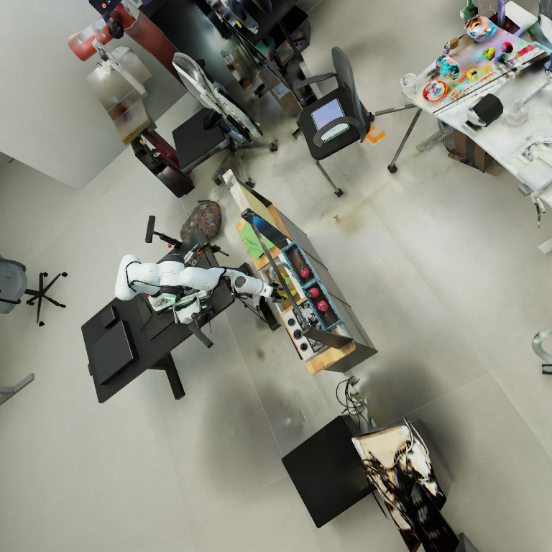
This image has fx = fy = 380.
(1) How far away from the viewer does the black box seen at (339,471) sit?
Solution: It's roughly 2.20 m from the lens.
(2) Tell me the distance between the camera and the spot at pixel (484,484).
Solution: Roughly 2.03 m from the viewpoint.
(3) Between the office chair seen at (192,135) and the teal planter box seen at (294,256), which is nearer the lens?
Solution: The teal planter box is closer.
(4) Which is further off, the spot at pixel (471,468) or the spot at pixel (397,180)?
Solution: The spot at pixel (397,180) is farther.
(5) Could you tell me how far apart the teal planter box seen at (294,256) and the spot at pixel (471,468) really are?
Solution: It comes to 1.50 m.
(6) What is the distance between the camera and the spot at pixel (227,410)?
Solution: Around 2.87 m.
(7) So how far away from us is the spot at pixel (288,536) in this picture?
Solution: It's about 2.42 m away.
